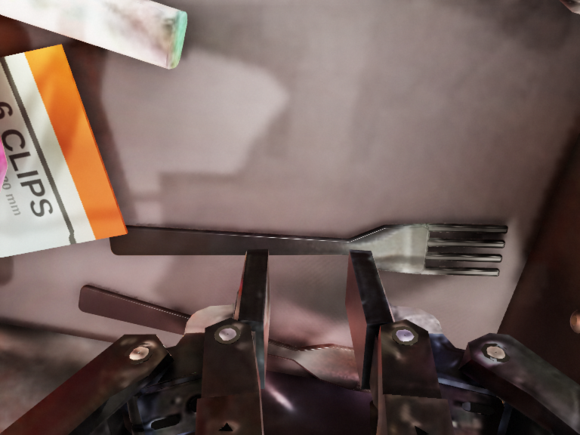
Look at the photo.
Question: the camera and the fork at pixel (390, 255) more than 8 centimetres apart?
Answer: yes

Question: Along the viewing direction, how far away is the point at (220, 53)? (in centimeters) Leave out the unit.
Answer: 17.6

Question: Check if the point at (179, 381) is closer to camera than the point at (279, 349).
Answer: yes

